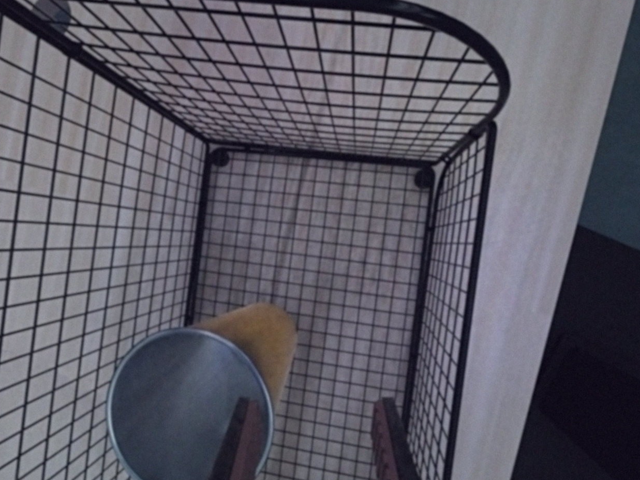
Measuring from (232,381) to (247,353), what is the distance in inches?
4.12

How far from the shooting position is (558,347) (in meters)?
0.514

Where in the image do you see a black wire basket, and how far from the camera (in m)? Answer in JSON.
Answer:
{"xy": [452, 26], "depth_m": 0.080}

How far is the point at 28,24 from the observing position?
0.377 ft

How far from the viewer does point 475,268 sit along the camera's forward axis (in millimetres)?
130

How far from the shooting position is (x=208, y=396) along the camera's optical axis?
19.5 centimetres

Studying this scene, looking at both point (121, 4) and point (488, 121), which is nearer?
point (121, 4)

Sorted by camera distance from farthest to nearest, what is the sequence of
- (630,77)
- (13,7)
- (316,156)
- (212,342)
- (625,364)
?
(630,77) > (625,364) > (316,156) > (212,342) > (13,7)

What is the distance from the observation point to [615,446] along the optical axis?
0.376m

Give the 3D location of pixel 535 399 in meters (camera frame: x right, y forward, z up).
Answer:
(0.407, 0.519, -0.301)

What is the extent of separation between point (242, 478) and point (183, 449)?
0.107 meters

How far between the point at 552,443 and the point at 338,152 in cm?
69.8

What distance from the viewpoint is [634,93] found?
0.789 metres

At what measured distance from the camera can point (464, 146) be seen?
0.166 metres

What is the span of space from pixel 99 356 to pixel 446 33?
23.6 centimetres

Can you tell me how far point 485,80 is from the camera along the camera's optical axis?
0.339 feet

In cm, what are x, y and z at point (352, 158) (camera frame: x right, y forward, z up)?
(2.8, 23.5, 6.9)

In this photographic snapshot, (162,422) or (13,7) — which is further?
(162,422)
